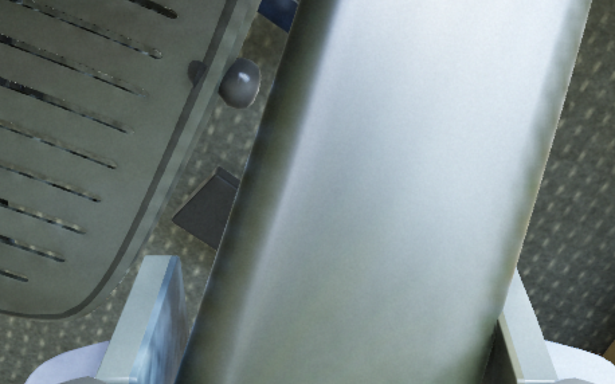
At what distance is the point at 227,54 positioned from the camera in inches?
16.48

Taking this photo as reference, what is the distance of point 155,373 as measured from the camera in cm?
12.6

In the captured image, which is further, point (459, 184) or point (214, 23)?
point (214, 23)

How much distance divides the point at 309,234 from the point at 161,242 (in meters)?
0.941

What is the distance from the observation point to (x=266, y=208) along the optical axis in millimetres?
120

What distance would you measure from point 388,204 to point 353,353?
0.025m

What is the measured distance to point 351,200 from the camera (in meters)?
0.120

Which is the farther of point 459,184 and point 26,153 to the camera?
point 26,153

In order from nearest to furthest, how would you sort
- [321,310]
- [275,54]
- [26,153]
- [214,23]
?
[321,310], [214,23], [26,153], [275,54]

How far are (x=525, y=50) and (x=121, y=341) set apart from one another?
8.4cm

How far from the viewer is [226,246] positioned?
123 millimetres

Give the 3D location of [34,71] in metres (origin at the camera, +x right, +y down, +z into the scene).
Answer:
(-0.164, -0.072, 0.455)

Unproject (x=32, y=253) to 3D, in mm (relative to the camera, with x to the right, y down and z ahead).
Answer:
(-181, 40, 496)

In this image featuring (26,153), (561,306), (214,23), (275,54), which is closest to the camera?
(214,23)

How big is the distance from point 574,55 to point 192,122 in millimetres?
327

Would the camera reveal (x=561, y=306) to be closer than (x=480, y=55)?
No

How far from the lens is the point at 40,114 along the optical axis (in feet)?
1.520

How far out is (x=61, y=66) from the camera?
0.451m

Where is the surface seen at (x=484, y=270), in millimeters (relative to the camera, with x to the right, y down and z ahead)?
(29, 13, 123)

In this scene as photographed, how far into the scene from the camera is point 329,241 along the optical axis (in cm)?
11.9

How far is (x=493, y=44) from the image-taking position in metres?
0.126

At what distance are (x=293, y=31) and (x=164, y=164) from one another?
33.5 centimetres

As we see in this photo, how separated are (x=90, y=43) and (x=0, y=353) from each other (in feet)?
2.765
